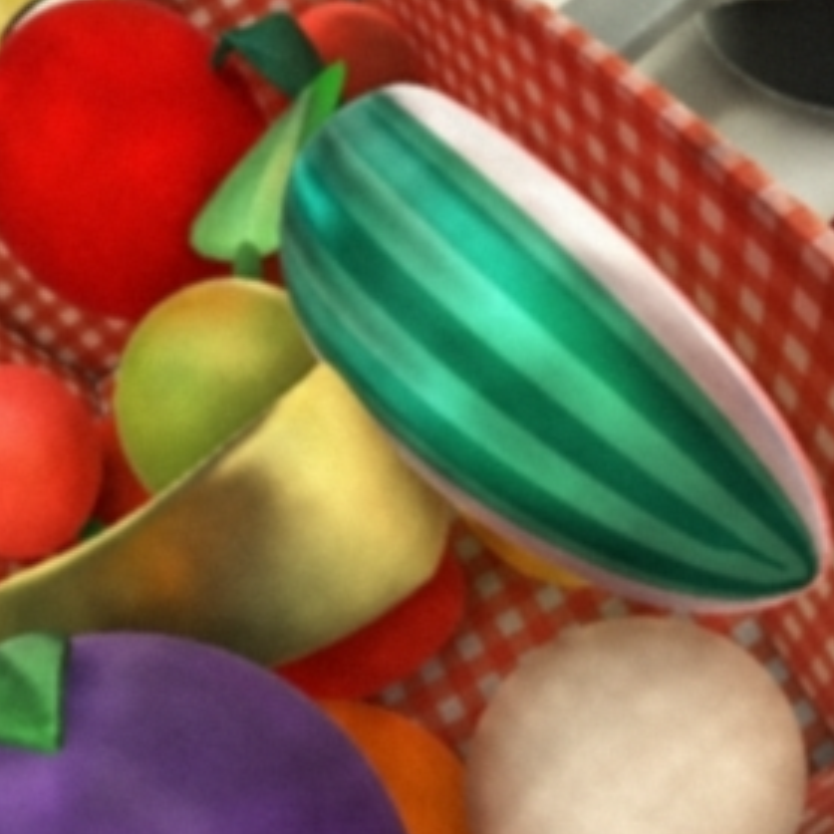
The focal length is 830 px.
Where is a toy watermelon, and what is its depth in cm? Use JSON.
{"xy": [461, 285], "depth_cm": 9.7}
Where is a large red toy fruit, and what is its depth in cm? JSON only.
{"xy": [159, 103], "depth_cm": 15.9}
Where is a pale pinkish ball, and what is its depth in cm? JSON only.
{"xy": [650, 745], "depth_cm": 10.7}
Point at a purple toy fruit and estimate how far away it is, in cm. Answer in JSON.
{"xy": [118, 817], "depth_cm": 6.6}
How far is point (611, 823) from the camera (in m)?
0.103
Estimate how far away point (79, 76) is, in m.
0.153
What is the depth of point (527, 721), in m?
0.119
